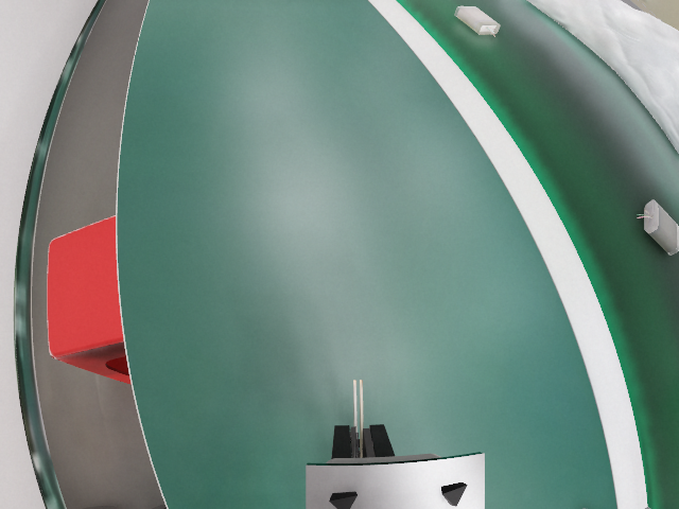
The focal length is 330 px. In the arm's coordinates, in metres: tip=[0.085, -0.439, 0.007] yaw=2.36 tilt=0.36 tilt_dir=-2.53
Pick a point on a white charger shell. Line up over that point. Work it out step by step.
White charger shell: pixel (659, 226)
Where the gripper would land: (349, 437)
Offset right in the picture ≈ 0.327 m
Offset up in the picture ≈ 0.148 m
Picture right, in the arm's axes = (cos(yaw), sin(yaw)) = (cos(2.36), sin(2.36)) = (-0.710, 0.704)
Picture up, in the arm's axes = (-sin(yaw), cos(yaw)) = (-0.704, -0.710)
Move = offset right * picture right + offset up * picture up = 0.327 * (-0.710, 0.704) + 0.148 * (-0.704, -0.710) = (-0.336, 0.125) m
Target = tip + move = (0.085, -0.439) + (-0.336, 0.125) = (-0.251, -0.314) m
Length of the move = sqrt((-0.336)^2 + 0.125^2) = 0.358 m
Lined up to begin with (within 0.02 m)? 0.358 >= 0.02, so no
